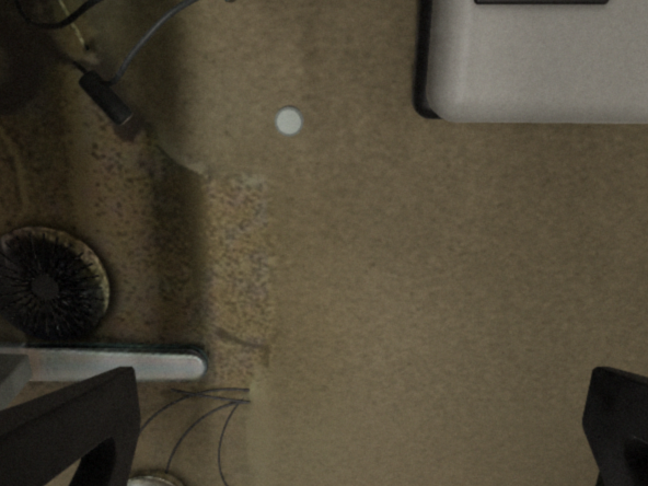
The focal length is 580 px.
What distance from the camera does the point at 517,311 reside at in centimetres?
102.4

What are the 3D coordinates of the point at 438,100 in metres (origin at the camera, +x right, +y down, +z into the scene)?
(0.141, -0.175, 0.725)

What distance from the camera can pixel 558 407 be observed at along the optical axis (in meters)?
1.09

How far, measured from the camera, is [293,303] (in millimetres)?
1021

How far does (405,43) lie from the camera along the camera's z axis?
870 millimetres

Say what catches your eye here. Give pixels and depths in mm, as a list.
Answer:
- dark round disc (60,270): 980 mm

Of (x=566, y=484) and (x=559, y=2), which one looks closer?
(x=559, y=2)

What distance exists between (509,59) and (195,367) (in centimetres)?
71.4

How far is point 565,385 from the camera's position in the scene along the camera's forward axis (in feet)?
3.54

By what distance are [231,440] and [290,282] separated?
36.6 cm

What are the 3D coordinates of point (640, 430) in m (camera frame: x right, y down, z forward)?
(0.053, 0.032, 0.097)

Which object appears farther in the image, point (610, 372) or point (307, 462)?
point (307, 462)

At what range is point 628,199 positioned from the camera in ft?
3.12

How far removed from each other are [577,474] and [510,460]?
140 millimetres

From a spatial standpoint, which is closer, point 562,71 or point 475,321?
point 562,71

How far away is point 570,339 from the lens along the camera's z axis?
1043mm

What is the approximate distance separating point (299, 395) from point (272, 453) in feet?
0.49

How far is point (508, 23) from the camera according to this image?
2.227ft
